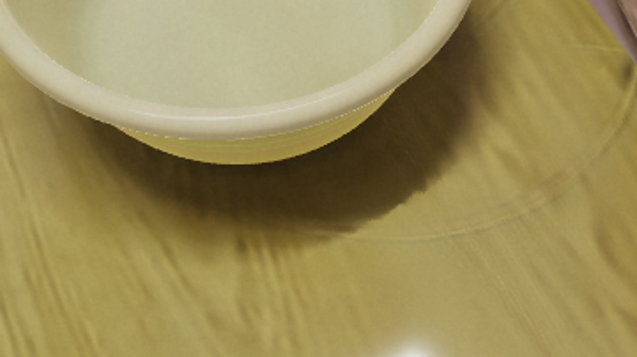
Operator: What depth would a depth sensor at the camera report for the spot at pixel x=176, y=91 (metres)? Leave out the unit.
Robot: 0.486
Operator: From the camera's point of view, which is nearer: the spot at pixel x=406, y=27 or the spot at pixel x=50, y=87?
Robot: spot at pixel x=50, y=87
Operator: Camera distance of the spot at pixel x=305, y=48 (metres)? Leave out the unit.
Robot: 0.497
Operator: the depth at the spot at pixel x=372, y=7 (metres)? Leave out the unit.
Robot: 0.510
Operator: how far between the spot at pixel x=50, y=87 and the spot at pixel x=176, y=91
In metres, please. Leave out the unit.
Robot: 0.098
Operator: Is the camera more than 1 meter away from the spot at pixel x=36, y=6?
Robot: no
Operator: Work out how far the spot at pixel x=324, y=78 is from the camera's viewpoint. In metres, please. Leave out the unit.
Robot: 0.487
